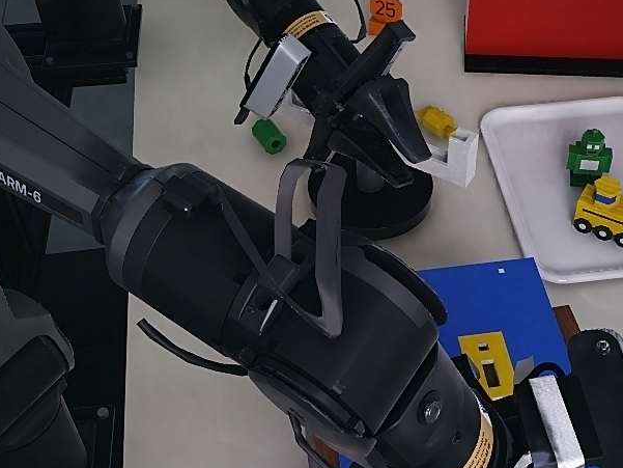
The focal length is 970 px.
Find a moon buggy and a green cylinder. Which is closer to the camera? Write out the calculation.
Moon buggy: pixel (600, 197), depth ≈ 94.0 cm
Green cylinder: pixel (271, 135), depth ≈ 105.7 cm
Compare the depths: 94.0 < 105.7
Closer to the camera: moon buggy
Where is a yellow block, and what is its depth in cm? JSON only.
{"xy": [440, 117], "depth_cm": 107.6}
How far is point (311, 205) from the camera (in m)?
1.001
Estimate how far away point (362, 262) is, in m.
0.351
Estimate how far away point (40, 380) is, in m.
0.675
